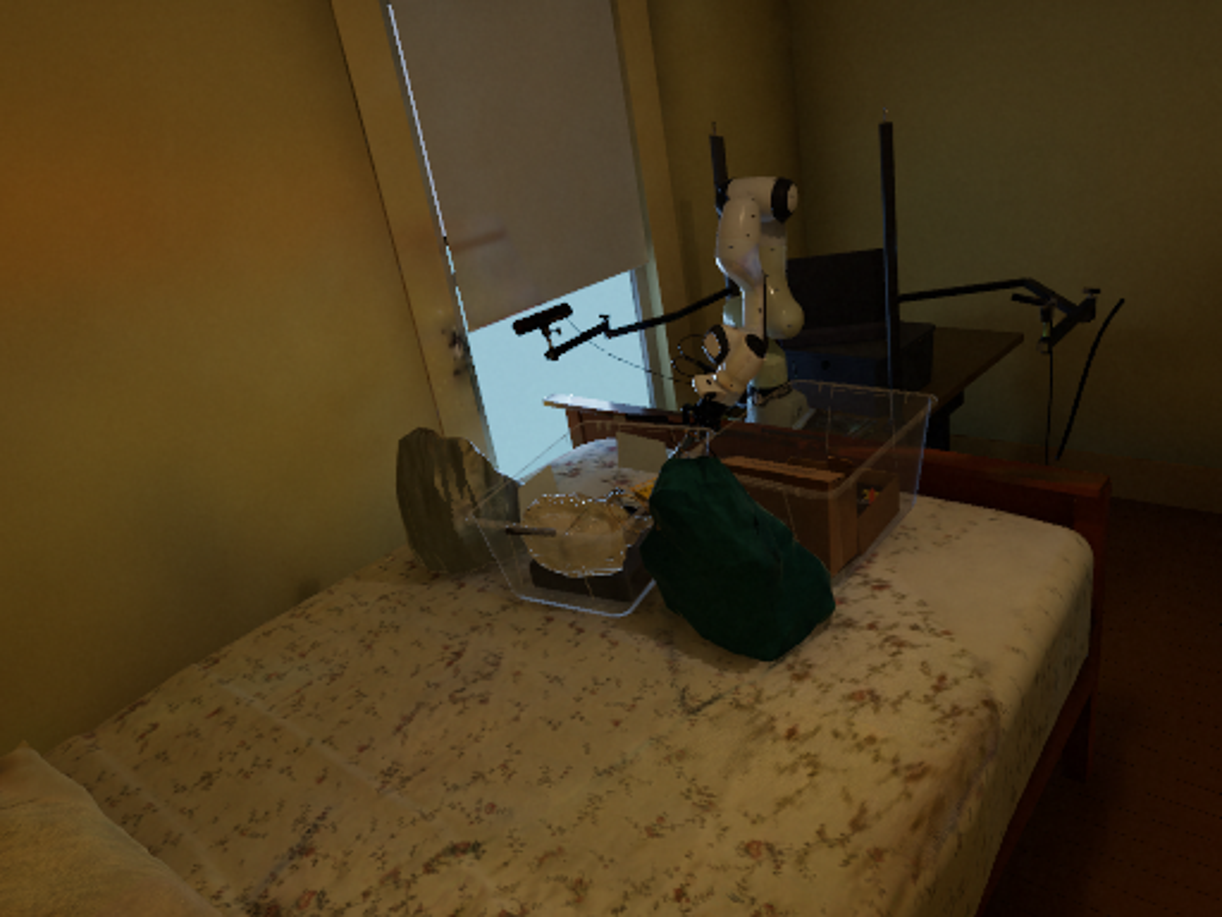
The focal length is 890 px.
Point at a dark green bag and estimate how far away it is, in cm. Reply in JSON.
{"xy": [762, 574], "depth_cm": 159.4}
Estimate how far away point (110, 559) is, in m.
2.129
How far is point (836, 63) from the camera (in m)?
3.483
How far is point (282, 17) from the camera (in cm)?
218.0
